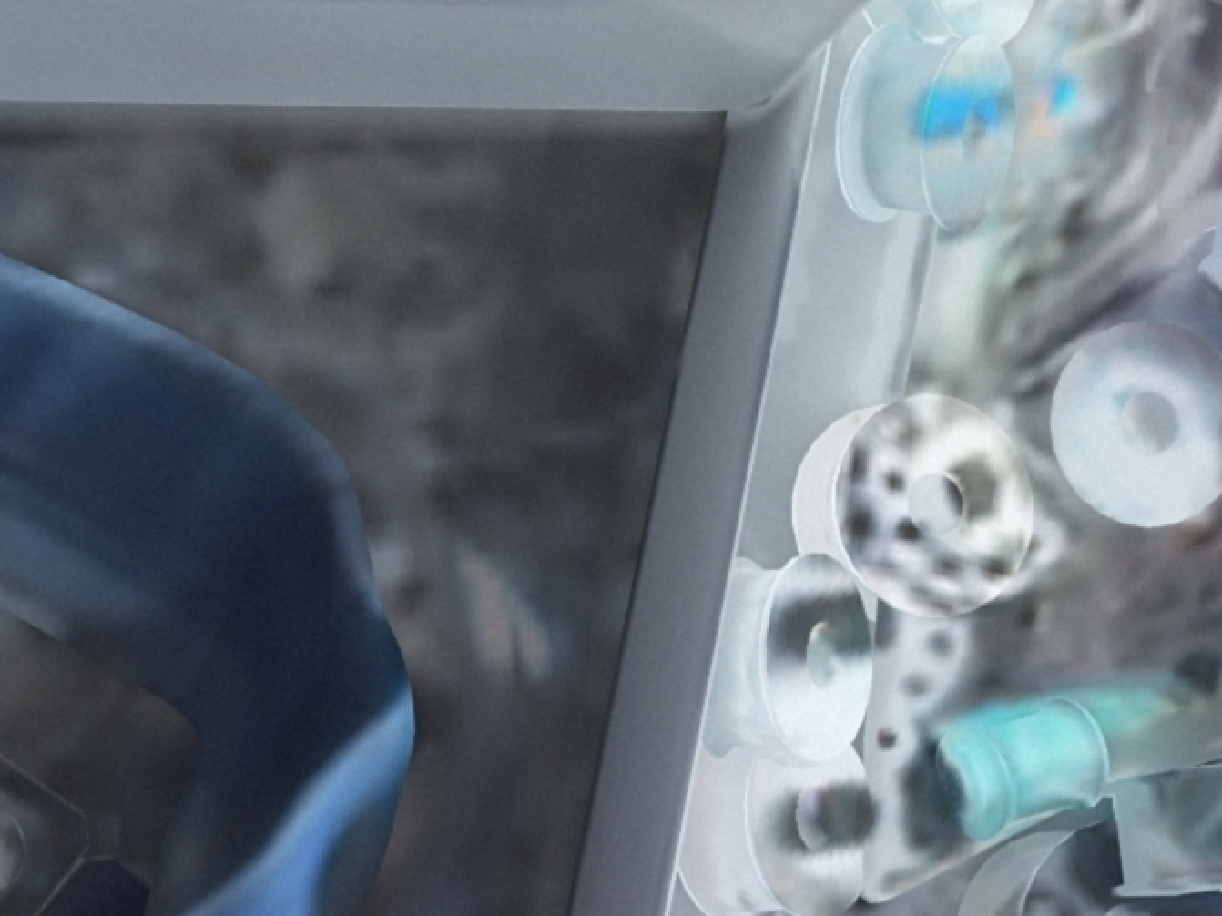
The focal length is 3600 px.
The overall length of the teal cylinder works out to 1.6 cm.
